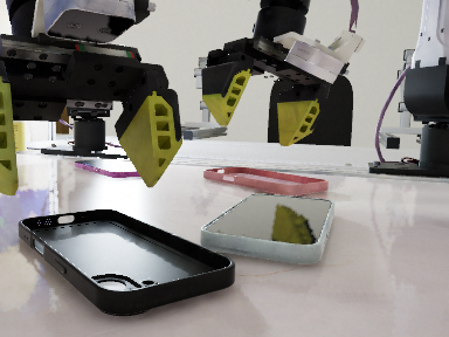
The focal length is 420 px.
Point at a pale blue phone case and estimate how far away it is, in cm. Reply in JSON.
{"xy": [212, 240], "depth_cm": 25.6}
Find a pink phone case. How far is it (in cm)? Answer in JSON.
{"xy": [311, 186], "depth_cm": 45.4}
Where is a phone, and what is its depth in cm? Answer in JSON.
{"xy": [256, 219], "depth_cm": 29.7}
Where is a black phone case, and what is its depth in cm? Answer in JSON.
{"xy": [117, 241], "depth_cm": 27.0}
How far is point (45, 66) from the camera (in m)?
0.291
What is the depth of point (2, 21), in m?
1.015
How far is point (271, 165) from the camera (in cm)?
69.6
